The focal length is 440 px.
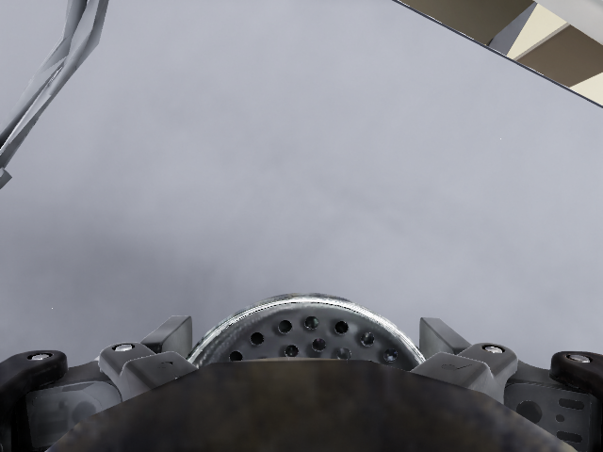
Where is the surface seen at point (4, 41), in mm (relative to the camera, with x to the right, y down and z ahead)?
(-157, -98, 232)

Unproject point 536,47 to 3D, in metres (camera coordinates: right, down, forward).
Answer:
(0.297, -0.225, 0.554)

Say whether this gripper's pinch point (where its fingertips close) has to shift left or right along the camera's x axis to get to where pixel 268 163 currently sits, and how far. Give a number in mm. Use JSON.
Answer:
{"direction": "left", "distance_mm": 20}

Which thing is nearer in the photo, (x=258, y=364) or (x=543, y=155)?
(x=258, y=364)

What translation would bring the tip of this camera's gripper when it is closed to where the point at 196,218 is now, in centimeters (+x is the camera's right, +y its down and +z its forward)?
(-5.9, -4.6, 6.7)

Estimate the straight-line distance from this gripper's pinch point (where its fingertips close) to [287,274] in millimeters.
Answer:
72

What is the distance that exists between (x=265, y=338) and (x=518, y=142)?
0.186 m

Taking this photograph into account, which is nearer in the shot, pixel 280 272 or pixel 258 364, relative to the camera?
pixel 258 364

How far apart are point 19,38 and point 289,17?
0.144 metres

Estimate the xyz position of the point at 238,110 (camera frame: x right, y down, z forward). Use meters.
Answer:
(-0.034, -0.062, 0.237)

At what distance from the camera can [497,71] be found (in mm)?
241

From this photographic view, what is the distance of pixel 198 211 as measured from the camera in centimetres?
23.8

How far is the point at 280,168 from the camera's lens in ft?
0.784

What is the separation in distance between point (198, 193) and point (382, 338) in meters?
0.139

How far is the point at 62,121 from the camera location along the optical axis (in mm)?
235

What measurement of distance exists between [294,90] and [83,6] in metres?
0.130

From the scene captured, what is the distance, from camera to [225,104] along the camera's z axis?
23.7cm

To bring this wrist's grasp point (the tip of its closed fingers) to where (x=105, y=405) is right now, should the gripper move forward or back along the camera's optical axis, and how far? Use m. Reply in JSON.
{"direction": "back", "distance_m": 0.063}

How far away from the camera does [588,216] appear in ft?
0.803

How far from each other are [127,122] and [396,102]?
0.146 m

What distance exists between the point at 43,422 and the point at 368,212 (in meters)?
0.177

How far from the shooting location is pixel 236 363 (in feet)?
0.126

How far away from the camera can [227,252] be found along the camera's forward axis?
0.785 feet

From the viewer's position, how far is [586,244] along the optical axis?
245 millimetres
